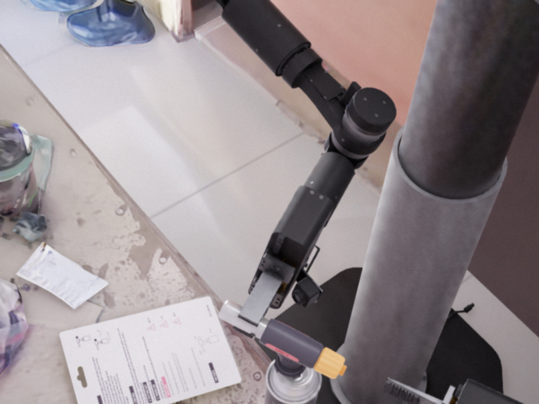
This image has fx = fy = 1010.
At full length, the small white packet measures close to 0.10 meters.
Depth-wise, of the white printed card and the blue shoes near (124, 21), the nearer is the white printed card.
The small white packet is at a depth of 1.37 meters.
